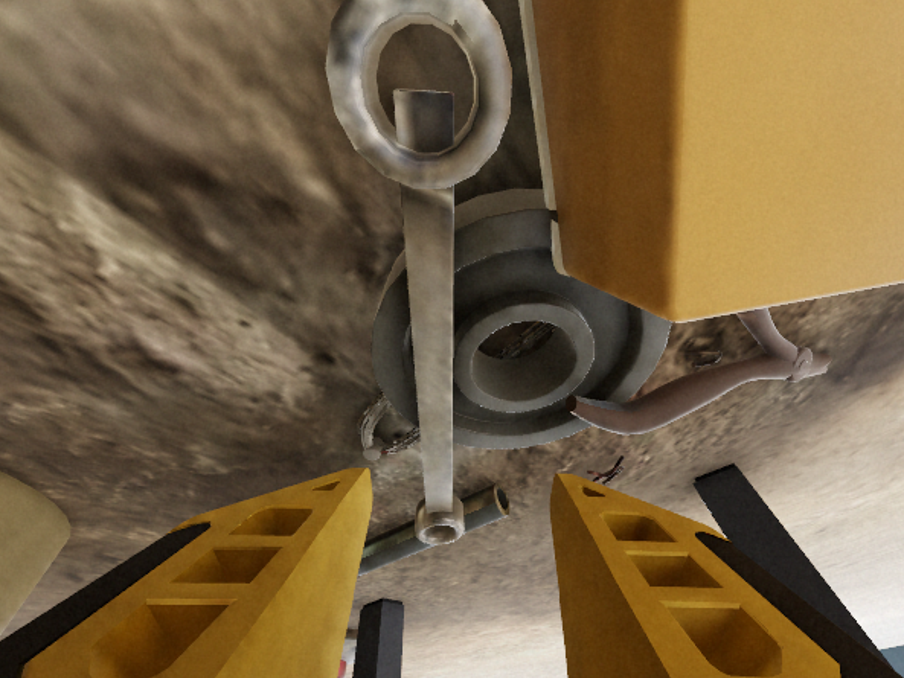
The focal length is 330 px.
How far should the hand move laterally to line up with pixel (901,236)? (Unit: centimeters) A rough figure will do. Reply in plain English.
Answer:
The left-right offset of pixel (901,236) with respect to the end effector is 10 centimetres right.
I need the distance from the fingertips to the spanner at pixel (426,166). (Unit: centimeters) A rough figure will do. Reply in plain English.
Answer:
The gap from the gripper tips to the spanner is around 8 centimetres.
How distant is pixel (477,124) from the gripper fingertips? (Unit: centimeters) A rough figure will do. Reply in plain English.
Answer:
The distance from the fingertips to pixel (477,124) is 9 centimetres.
What forward distance along the tool axis separates the fingertips from pixel (901,236)? (Unit: centimeters) A rough figure will do. Reply in plain English.
Answer:
The axial distance from the jaws to pixel (901,236) is 1 centimetre.
